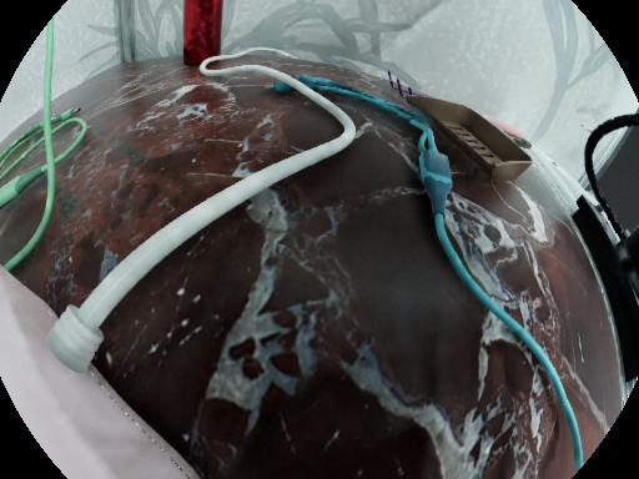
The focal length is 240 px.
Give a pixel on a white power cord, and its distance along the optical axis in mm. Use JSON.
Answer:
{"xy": [175, 231], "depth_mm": 49}

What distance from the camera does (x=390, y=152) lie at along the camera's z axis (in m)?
0.122

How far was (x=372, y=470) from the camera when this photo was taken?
3.7 cm

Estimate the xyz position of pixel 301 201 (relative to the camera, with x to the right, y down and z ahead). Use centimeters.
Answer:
(-0.7, -1.4, 8.6)

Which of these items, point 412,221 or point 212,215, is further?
point 412,221

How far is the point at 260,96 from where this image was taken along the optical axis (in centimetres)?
14.7

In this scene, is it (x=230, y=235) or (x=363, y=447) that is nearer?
(x=363, y=447)

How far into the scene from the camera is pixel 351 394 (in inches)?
1.94

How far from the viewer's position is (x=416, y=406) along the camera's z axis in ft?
0.159

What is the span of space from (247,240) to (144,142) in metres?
0.092

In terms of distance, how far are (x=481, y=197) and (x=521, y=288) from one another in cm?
5.9

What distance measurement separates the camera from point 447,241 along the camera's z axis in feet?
0.265

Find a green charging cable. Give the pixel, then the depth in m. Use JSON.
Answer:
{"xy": [53, 187], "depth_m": 0.048}

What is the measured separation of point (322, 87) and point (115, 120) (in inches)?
6.24

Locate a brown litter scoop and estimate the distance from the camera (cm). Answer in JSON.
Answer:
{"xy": [462, 116], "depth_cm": 18.2}

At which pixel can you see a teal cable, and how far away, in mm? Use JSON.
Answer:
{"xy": [437, 183], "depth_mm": 94}

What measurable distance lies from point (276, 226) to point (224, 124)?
8.1cm

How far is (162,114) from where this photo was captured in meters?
0.119

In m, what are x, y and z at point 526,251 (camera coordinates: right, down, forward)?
(0.112, 0.006, 0.096)

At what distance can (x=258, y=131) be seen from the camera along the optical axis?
11.4 centimetres

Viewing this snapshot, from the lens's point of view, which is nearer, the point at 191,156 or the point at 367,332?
the point at 367,332
